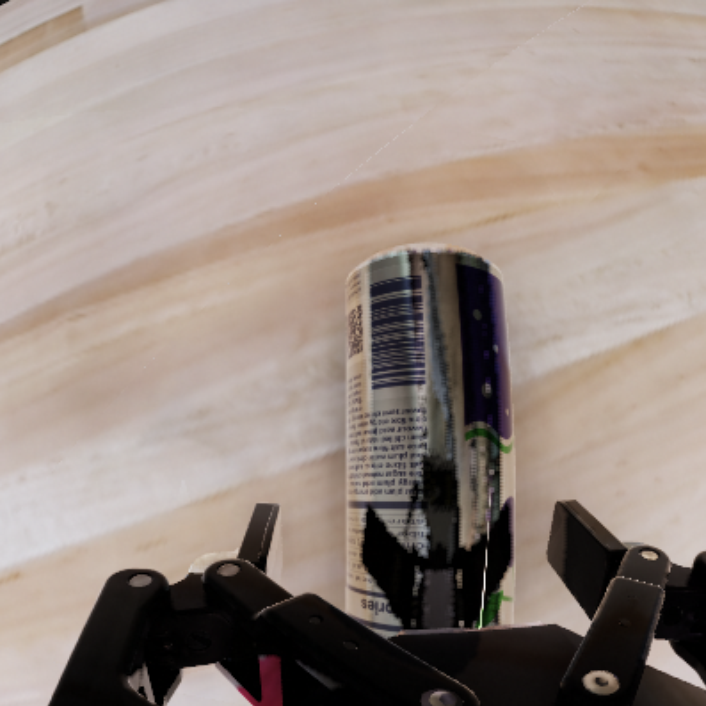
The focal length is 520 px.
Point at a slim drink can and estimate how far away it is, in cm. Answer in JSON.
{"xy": [402, 381], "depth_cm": 14.2}
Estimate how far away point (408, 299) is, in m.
0.144
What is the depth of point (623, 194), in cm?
20.5
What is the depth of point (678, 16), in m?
0.228
